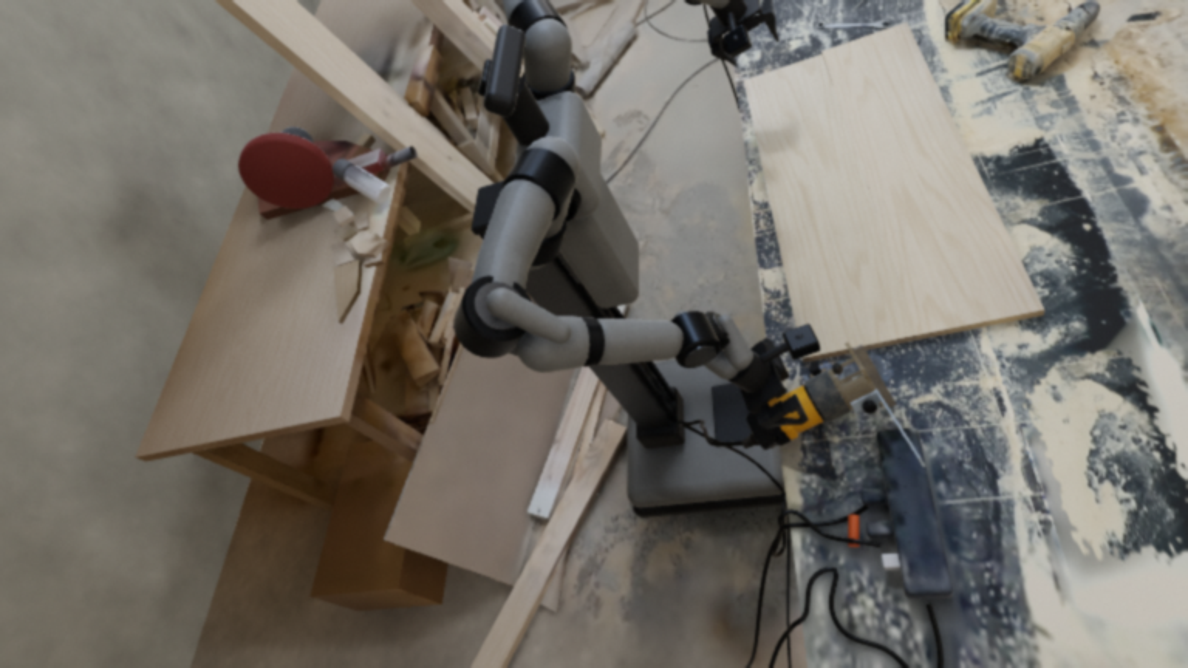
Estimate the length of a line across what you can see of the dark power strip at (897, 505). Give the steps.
Actual size ~ 24.2 cm
Endpoints: (881, 430), (918, 598)
Size in pixels = sqrt((918 - 881)**2 + (598 - 430)**2) = 172 px
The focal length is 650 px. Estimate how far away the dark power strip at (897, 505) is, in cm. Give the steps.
Depth = focal length * actual size / size in pixels = 650 * 24.2 / 172 = 91.5 cm
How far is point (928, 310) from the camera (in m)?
1.097
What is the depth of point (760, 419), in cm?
96.9
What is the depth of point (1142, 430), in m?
0.906
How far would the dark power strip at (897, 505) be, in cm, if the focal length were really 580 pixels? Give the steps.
Depth = focal length * actual size / size in pixels = 580 * 24.2 / 172 = 81.6 cm
